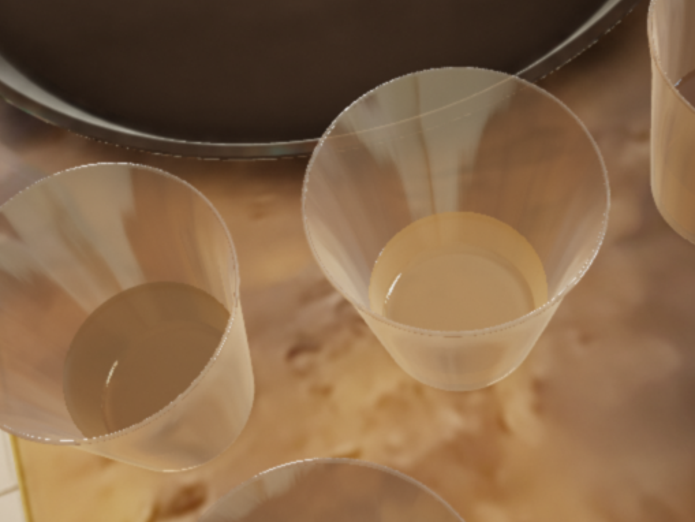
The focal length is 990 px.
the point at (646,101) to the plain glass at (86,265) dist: 20 centimeters
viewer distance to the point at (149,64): 38 centimeters
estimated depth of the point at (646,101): 35 centimeters
